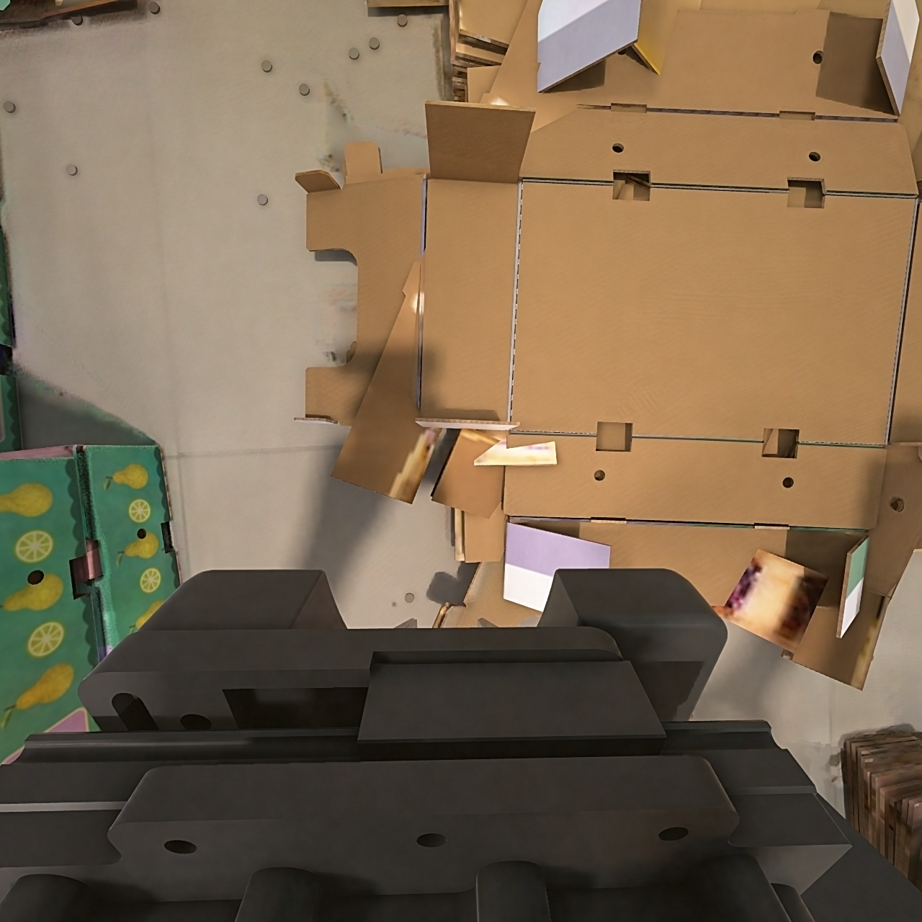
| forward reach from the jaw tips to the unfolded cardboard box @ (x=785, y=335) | 26.0 centimetres. |
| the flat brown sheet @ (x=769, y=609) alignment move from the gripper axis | 32.7 centimetres to the right, then 15.9 centimetres down. |
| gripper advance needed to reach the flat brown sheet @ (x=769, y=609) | 14.7 centimetres. |
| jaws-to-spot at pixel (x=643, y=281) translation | 19.6 centimetres to the right, then 14.7 centimetres up, then 28.1 centimetres forward. |
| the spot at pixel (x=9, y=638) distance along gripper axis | 8.8 centimetres. |
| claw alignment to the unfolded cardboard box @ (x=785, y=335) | 34.2 centimetres to the right, then 9.8 centimetres up. |
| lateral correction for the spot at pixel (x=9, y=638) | Left. |
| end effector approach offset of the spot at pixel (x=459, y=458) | 21.4 centimetres. |
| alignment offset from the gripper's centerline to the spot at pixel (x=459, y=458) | 1.0 centimetres to the right, then 1.6 centimetres down. |
